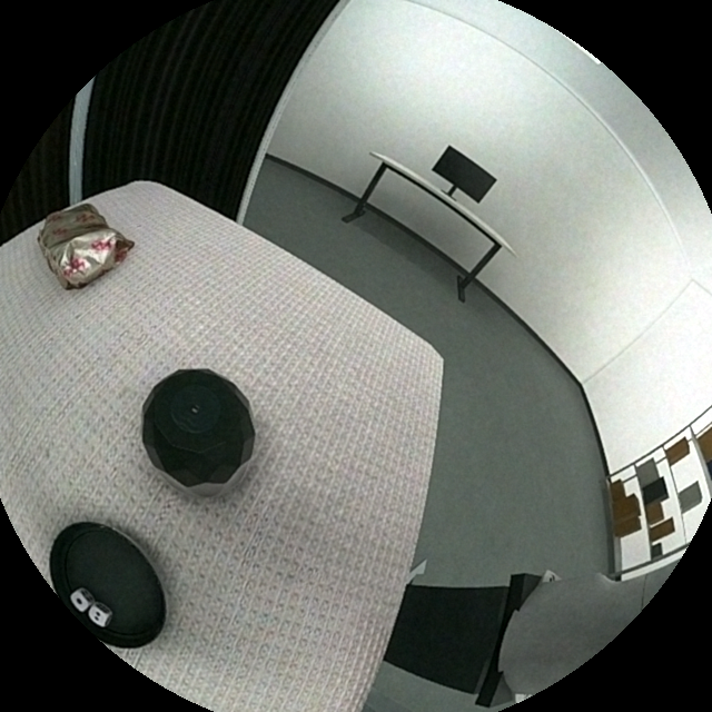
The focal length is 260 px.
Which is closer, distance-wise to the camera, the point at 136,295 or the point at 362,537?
the point at 362,537

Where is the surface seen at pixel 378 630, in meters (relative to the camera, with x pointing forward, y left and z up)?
(0.120, -0.017, -0.205)

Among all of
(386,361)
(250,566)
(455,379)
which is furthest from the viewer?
(455,379)

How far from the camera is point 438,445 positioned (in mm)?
1190

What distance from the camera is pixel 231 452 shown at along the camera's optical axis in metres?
0.116

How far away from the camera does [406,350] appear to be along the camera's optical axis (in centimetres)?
33.5

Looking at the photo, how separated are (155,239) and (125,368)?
7.57 inches

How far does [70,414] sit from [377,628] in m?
0.277

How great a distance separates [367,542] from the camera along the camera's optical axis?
168 mm

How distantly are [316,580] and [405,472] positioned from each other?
12.5cm

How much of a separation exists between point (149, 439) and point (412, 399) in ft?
0.819

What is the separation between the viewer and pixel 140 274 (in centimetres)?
20.6

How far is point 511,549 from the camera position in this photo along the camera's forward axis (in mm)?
966

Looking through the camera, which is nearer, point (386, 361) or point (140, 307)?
point (140, 307)

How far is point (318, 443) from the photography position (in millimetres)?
204

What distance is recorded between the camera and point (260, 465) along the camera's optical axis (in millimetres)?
171

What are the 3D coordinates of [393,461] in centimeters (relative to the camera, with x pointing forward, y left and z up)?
(22.6, -3.4, -9.6)
